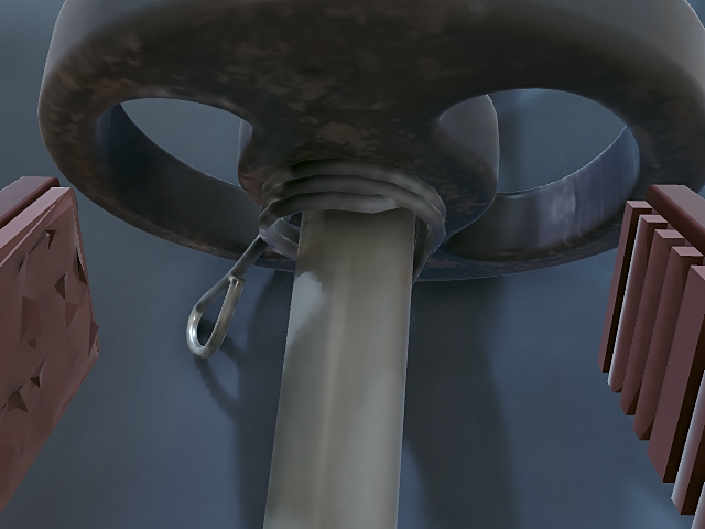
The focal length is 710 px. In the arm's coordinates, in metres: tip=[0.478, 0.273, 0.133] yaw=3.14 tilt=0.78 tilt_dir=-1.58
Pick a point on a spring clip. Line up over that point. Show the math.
Spring clip: pixel (390, 193)
Where the gripper would land: (350, 382)
Error right in the image ~ 0.008 m
Error up in the image ~ 0.038 m
Image right, in the arm's axes = (cos(yaw), sin(yaw)) = (cos(3.14), sin(3.14)) = (-1.000, 0.002)
Image up, in the arm's axes = (-sin(yaw), cos(yaw)) = (-0.002, -1.000)
Move = error right * image right + error up * image up = 0.008 * (-1.000, 0.002) + 0.038 * (-0.002, -1.000) = (-0.008, -0.038) m
New position = tip + move = (0.478, 0.273) + (-0.008, -0.038) = (0.470, 0.235) m
Length of the move = sqrt((-0.008)**2 + (-0.038)**2) = 0.039 m
Lined up before moving (within 0.02 m)? 0.039 >= 0.02, so no
